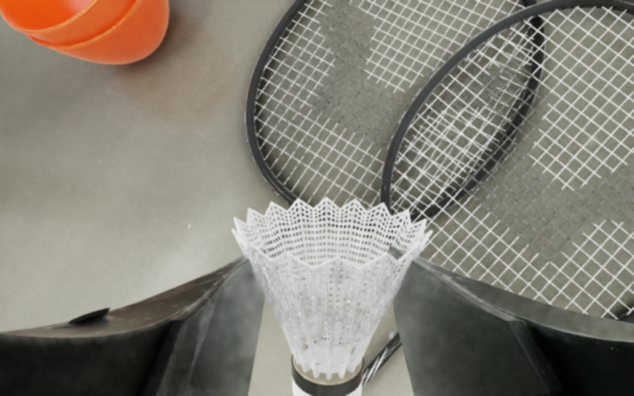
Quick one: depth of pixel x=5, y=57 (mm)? Approximately 313mm.
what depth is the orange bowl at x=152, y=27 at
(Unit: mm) The depth is 247mm.
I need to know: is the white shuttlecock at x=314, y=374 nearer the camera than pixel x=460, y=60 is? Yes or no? yes
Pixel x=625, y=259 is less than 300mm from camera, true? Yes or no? yes
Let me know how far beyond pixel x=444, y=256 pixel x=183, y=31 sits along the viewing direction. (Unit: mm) It's 64mm deeper.
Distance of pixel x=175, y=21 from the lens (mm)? It's 291mm away.
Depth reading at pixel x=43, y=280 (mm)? 266mm from the camera.
